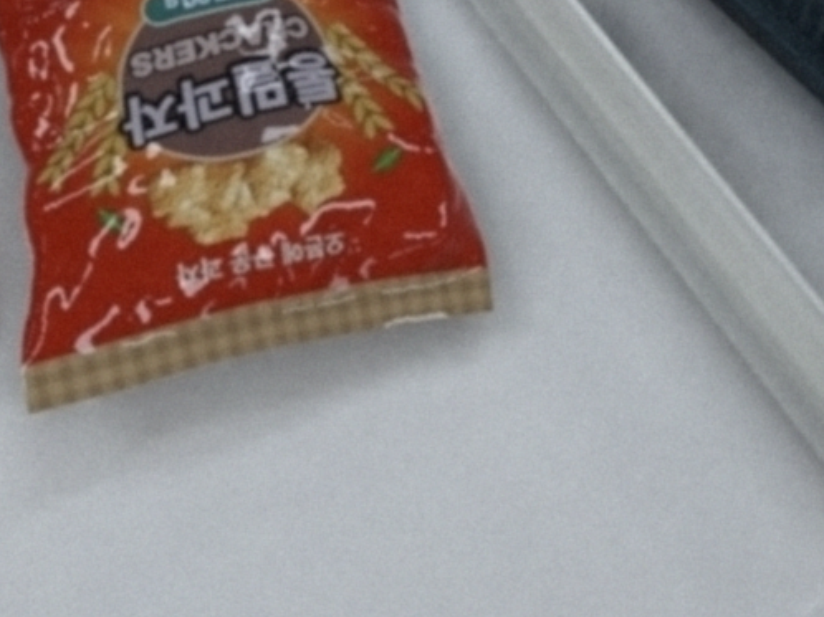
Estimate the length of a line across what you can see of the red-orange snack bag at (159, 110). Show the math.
Physical size ≈ 14.7 cm
Endpoints: (13, 133), (418, 70)
Apparent size = √((418 - 13)² + (133 - 70)²) = 410 px
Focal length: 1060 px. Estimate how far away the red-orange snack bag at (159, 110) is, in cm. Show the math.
Distance from the camera = focal length · physical size / apparent size = 1060 · 14.7 / 410 = 38.0 cm
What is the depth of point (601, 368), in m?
0.385
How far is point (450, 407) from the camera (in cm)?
37.7
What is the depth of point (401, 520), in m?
0.360
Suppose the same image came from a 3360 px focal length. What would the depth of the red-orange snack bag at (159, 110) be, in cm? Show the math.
Distance from the camera = focal length · physical size / apparent size = 3360 · 14.7 / 410 = 120.5 cm
